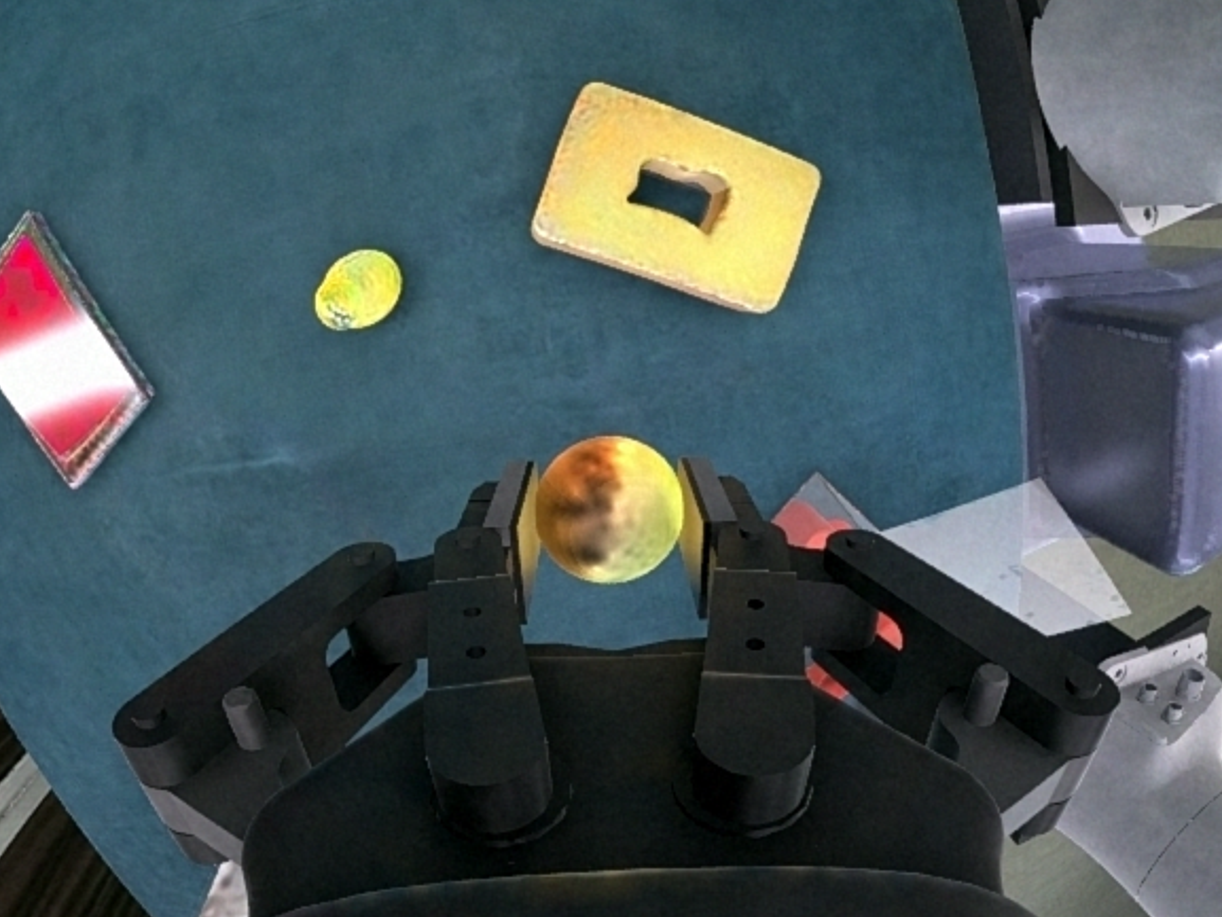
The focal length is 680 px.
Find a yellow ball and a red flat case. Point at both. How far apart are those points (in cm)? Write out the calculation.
Yellow ball: pixel (606, 532), depth ~ 14.0 cm
Red flat case: pixel (83, 386), depth ~ 25.9 cm
Gap across the image ~ 27.0 cm
Depth gap = 25.9 - 14.0 = 11.9 cm
Distance = sqrt(gap across the image**2 + depth gap**2) = sqrt(27.0**2 + 11.9**2) = 29.5 cm
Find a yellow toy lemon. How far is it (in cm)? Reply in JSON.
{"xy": [373, 291], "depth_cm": 25.9}
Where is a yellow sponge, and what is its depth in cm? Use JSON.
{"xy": [600, 155], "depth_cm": 25.7}
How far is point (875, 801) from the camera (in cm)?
6.0
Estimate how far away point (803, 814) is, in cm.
6.0
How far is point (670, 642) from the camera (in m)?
0.091
